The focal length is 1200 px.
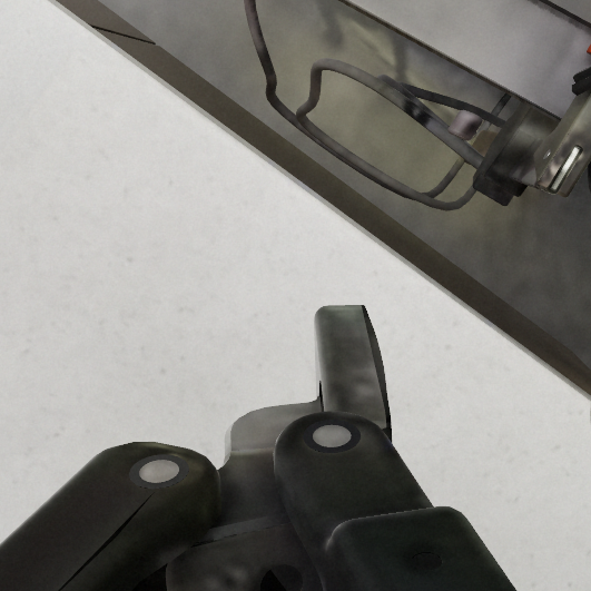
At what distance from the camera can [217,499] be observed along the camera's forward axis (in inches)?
4.69

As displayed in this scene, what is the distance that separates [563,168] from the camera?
1.719ft

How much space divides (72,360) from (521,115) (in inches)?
10.19

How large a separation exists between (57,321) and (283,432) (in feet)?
1.354

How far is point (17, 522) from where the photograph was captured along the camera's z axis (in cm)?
54.2

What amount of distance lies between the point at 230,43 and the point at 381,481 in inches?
50.13

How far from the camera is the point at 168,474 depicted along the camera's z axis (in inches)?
4.67

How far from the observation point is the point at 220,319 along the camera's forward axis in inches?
20.66

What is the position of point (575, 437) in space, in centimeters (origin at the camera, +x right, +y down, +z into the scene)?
(12.3, 6.2, 53.2)

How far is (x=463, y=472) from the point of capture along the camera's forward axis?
53.6 centimetres

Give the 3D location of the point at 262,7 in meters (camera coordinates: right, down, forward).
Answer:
(-0.038, -0.325, 1.343)

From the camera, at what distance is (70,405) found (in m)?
0.532

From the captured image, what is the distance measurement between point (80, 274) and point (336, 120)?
2.871ft

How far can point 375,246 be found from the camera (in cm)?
51.9

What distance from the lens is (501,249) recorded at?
1388mm

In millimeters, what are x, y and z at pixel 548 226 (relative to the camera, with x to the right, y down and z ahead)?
(289, -79, 1383)

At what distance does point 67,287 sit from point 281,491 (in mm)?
413

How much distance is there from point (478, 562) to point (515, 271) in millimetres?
1318
